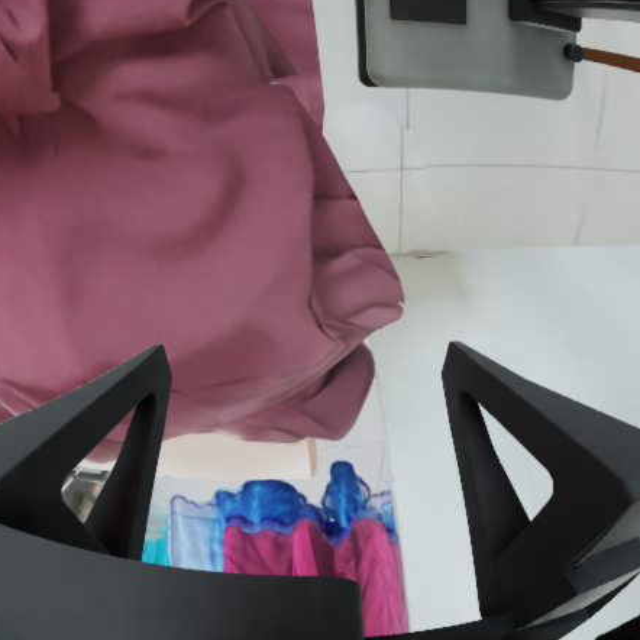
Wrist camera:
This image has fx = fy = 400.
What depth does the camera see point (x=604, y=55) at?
approximately 63.9 centimeters
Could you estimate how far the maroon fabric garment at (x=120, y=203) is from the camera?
approximately 16.1 centimeters
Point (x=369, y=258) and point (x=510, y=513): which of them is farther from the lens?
point (x=369, y=258)
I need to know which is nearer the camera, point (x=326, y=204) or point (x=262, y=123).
point (x=262, y=123)
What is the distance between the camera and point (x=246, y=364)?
approximately 23.0 centimeters
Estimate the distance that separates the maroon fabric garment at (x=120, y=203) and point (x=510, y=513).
approximately 18.8 centimeters
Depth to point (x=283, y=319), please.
approximately 21.0 centimeters
